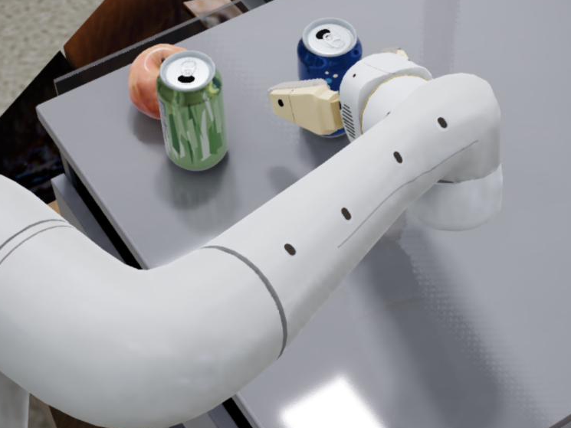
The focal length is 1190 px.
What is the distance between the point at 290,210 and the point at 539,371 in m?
0.386

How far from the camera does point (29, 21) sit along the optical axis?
265.5 centimetres

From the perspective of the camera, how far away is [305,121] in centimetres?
113.9

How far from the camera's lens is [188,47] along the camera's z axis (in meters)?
1.349

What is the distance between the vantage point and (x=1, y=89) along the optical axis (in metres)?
2.524

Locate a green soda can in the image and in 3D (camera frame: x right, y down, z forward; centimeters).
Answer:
(190, 87), at (-9.2, -12.2, 114.5)

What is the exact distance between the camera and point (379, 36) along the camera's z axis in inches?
53.23

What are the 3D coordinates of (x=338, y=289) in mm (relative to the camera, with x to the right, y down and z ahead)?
(51, 72, 1136)

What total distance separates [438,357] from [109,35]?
3.454 ft

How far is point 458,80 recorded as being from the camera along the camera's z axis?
94.1cm

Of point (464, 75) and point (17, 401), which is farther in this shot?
point (464, 75)

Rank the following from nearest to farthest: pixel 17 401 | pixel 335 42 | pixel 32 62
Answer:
pixel 17 401, pixel 335 42, pixel 32 62

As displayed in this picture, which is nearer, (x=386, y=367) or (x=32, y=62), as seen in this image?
(x=386, y=367)

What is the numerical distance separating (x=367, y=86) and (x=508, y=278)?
243 millimetres

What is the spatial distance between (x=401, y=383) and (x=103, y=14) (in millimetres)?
1110

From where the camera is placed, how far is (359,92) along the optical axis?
104.7 cm

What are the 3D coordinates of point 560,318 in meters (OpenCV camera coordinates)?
(0.257, 0.097, 1.109)

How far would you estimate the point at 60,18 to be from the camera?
2658mm
